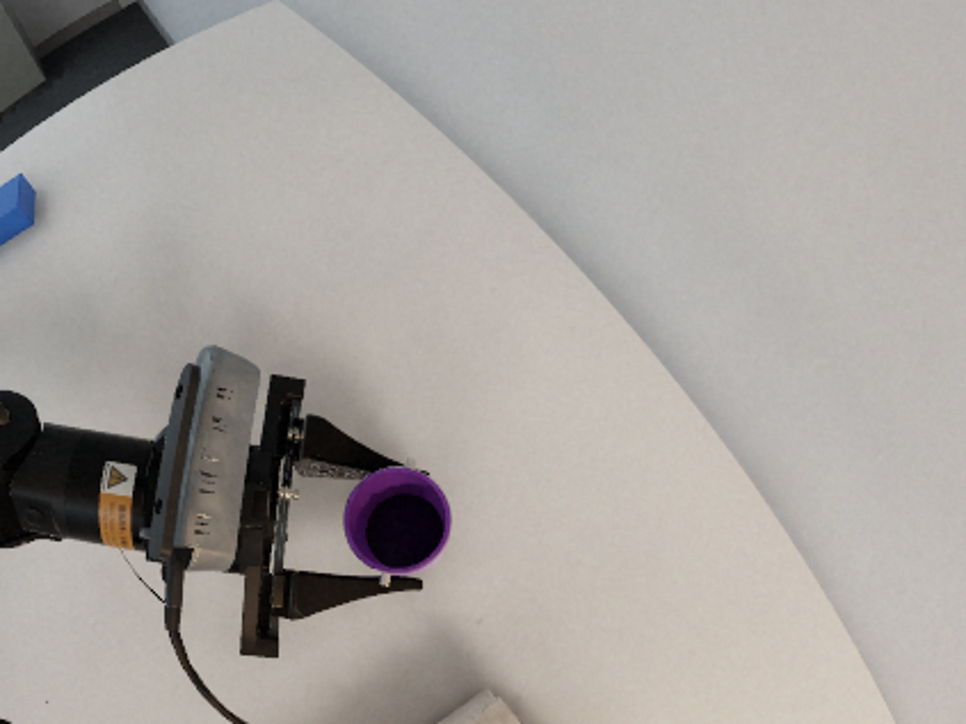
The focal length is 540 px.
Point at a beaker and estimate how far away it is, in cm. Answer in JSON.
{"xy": [393, 512], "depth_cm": 30.4}
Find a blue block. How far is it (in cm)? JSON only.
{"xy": [12, 202], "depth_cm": 40.8}
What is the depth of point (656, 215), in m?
0.295
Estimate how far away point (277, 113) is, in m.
0.475
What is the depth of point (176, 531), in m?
0.173
